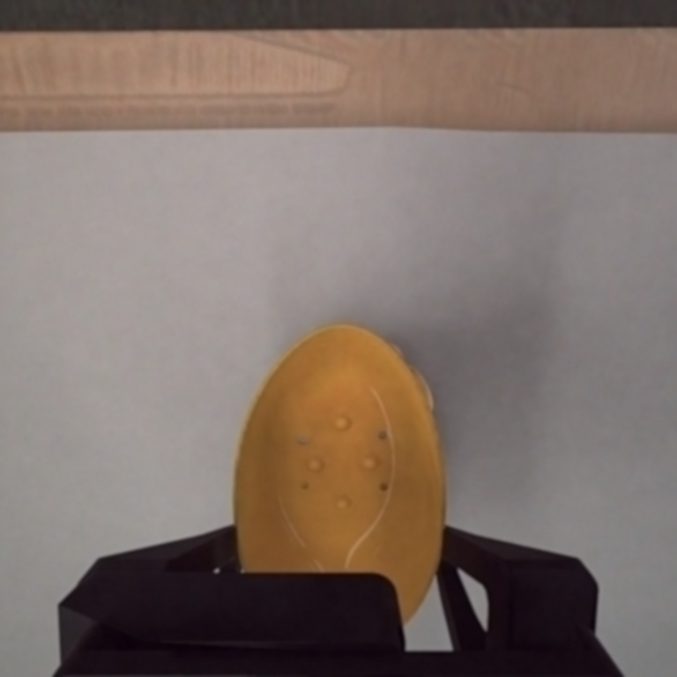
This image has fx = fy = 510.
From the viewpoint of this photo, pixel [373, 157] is 0.22 m away.
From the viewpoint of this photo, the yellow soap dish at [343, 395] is 0.20 m away.
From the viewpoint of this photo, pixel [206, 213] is 0.22 m away.
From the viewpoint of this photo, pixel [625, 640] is 0.30 m away.
